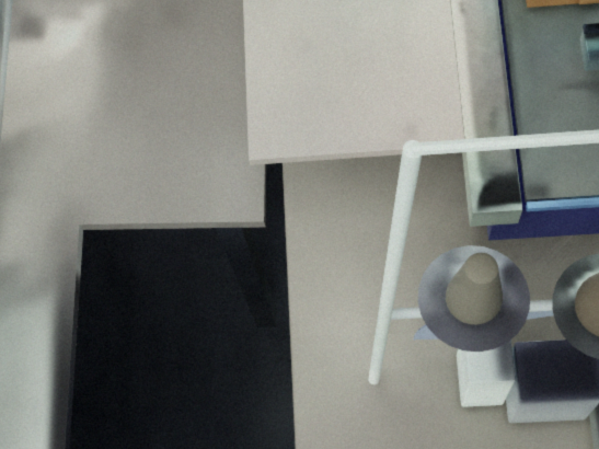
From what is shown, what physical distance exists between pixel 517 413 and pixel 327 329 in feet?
0.88

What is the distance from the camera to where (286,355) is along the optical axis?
2460 millimetres

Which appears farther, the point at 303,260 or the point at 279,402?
the point at 279,402

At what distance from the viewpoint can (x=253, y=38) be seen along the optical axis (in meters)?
1.61

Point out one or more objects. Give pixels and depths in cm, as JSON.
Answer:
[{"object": "beige thread cone", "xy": [473, 302], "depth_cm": 121.8}]

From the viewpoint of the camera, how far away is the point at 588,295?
4.042 ft

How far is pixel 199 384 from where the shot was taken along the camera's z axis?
8.045 ft

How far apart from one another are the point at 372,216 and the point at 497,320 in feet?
1.32

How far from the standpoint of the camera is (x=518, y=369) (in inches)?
55.78

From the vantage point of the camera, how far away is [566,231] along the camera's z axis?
1.60 metres

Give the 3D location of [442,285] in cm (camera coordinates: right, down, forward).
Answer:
(15.1, 6.4, 128.6)

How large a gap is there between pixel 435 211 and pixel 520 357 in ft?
0.94

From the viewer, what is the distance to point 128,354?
2.48 m

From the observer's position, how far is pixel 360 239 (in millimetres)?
1633

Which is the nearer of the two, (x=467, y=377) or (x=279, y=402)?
(x=467, y=377)

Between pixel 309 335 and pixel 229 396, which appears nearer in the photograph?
pixel 309 335

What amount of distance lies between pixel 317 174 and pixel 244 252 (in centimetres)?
33.9

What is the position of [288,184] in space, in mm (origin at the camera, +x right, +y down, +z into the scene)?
(-15, -55, 1666)
